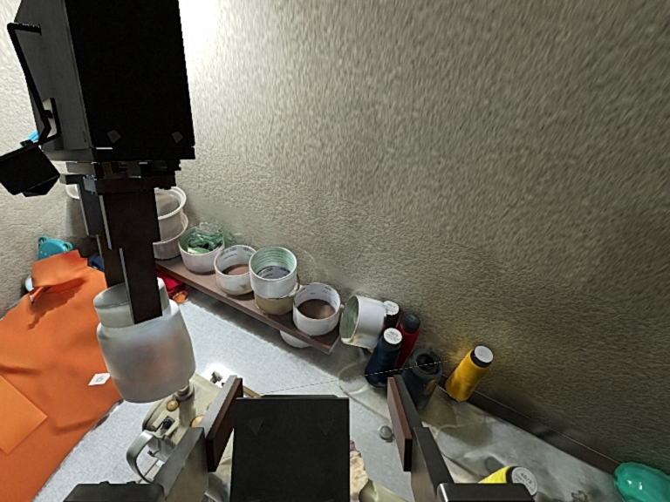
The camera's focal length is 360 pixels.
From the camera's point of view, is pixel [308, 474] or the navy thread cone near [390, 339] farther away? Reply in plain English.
Ranking the navy thread cone near [390, 339] and pixel [308, 474] by depth, the farther comes out as the navy thread cone near [390, 339].
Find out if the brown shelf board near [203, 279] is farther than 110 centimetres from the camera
no
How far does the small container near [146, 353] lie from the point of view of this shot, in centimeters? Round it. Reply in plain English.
The estimated depth of the small container near [146, 353] from the camera is 22 centimetres.
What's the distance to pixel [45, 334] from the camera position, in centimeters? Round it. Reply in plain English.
The scene depth at pixel [45, 334] is 63 centimetres.
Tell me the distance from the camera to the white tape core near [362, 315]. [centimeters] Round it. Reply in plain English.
Seen from the camera, the white tape core near [362, 315] lies at a depth of 58 centimetres.
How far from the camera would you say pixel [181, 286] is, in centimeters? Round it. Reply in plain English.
From the viewpoint of this photo, pixel [181, 286] is 73 centimetres away.
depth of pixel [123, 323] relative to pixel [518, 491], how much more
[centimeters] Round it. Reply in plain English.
Pixel [123, 323] sits deeper in the scene than pixel [518, 491], by 12 centimetres.
